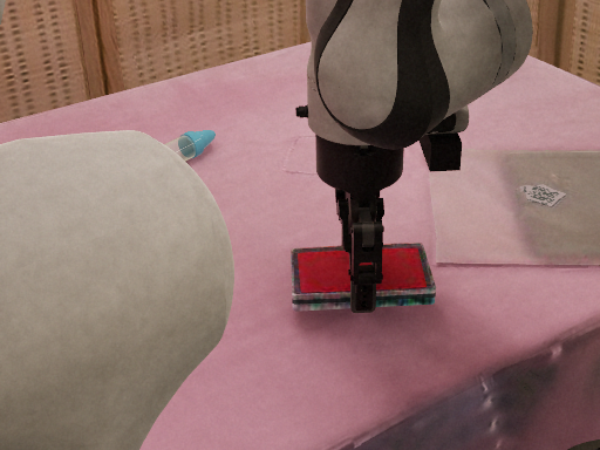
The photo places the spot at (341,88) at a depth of 25.8 inches.
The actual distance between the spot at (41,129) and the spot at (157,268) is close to 38.0 inches.
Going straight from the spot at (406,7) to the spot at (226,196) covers 20.4 inches.
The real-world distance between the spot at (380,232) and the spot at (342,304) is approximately 4.0 inches.
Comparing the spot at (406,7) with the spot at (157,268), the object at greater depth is the spot at (406,7).
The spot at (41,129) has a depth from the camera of 49.4 inches.
